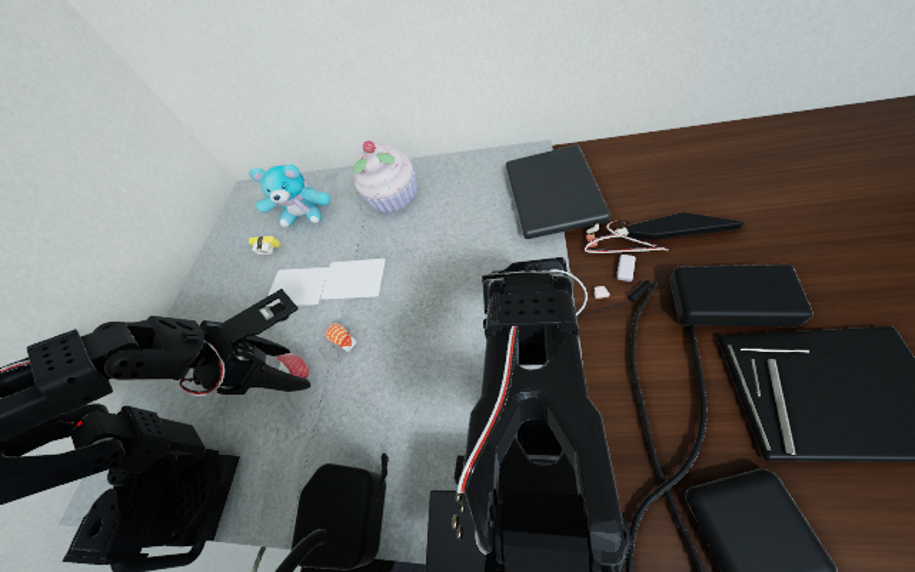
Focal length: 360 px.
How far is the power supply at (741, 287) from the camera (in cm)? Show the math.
True span ≈ 6.3 cm
Edges: (741, 265), (741, 325)
Span in pixels = 325 − 265 = 60 px
Depth = focal length × true span ÷ span in pixels = 360 × 6.3 ÷ 60 = 37.8 cm
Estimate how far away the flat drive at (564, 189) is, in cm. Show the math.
True span ≈ 11.2 cm
Edges: (514, 202), (595, 182)
Span in pixels = √((595 − 514)² + (202 − 182)²) = 83 px
Depth = focal length × true span ÷ span in pixels = 360 × 11.2 ÷ 83 = 48.6 cm
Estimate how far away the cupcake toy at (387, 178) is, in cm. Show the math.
True span ≈ 10.1 cm
Edges: (354, 165), (416, 191)
Span in pixels = √((416 − 354)² + (191 − 165)²) = 67 px
Depth = focal length × true span ÷ span in pixels = 360 × 10.1 ÷ 67 = 54.3 cm
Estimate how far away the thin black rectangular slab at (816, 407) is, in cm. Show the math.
True span ≈ 12.3 cm
Edges: (816, 330), (816, 461)
Span in pixels = 461 − 330 = 131 px
Depth = focal length × true span ÷ span in pixels = 360 × 12.3 ÷ 131 = 33.8 cm
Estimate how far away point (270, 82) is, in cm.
54.8
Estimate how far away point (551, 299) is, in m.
0.21
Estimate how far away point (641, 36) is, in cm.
46.0
